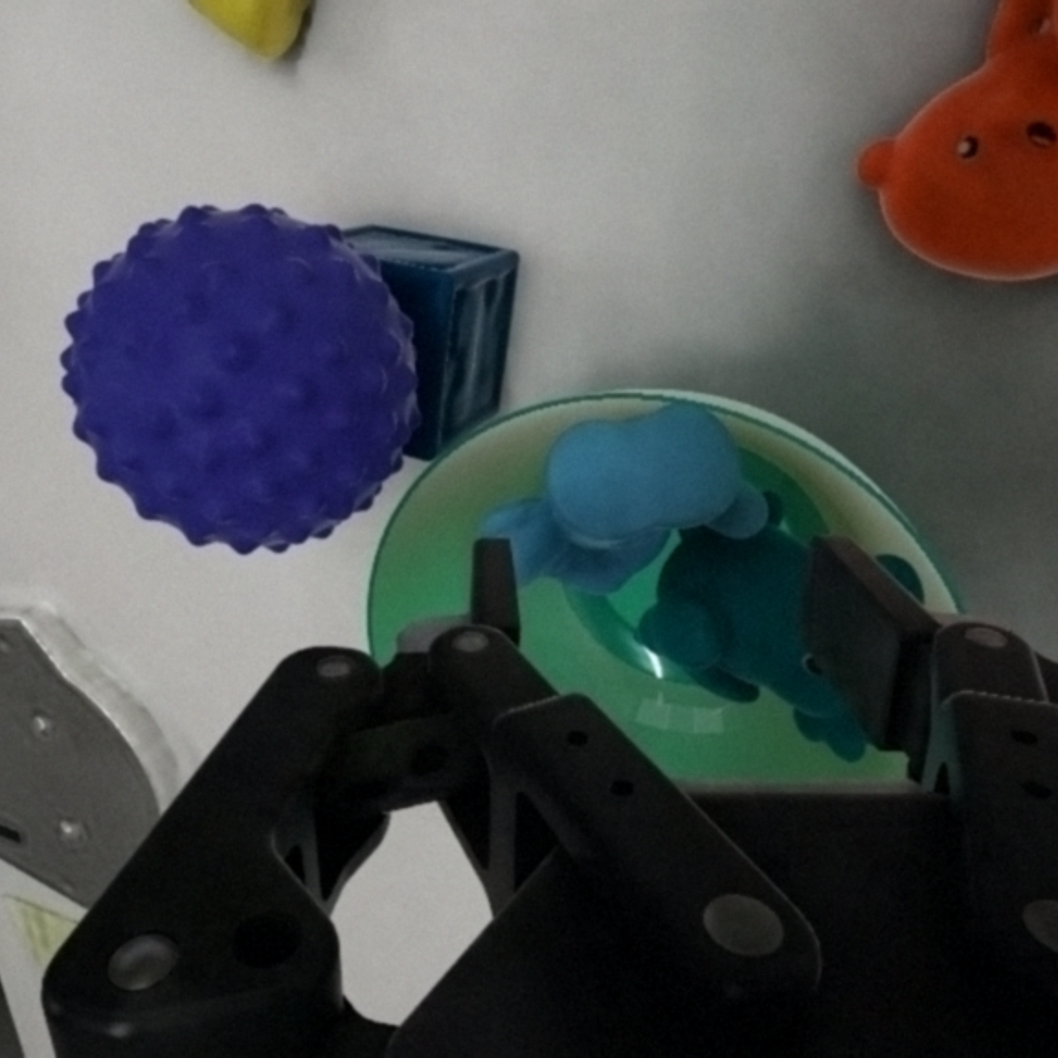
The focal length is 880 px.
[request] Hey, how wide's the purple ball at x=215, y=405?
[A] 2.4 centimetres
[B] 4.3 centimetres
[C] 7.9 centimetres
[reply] [C] 7.9 centimetres
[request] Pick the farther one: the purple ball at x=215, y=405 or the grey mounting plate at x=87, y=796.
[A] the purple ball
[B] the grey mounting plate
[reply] [B] the grey mounting plate
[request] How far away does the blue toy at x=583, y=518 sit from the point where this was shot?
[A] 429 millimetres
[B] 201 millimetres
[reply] [B] 201 millimetres
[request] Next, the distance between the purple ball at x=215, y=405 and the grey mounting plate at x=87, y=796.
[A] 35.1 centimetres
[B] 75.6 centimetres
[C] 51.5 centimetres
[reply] [A] 35.1 centimetres
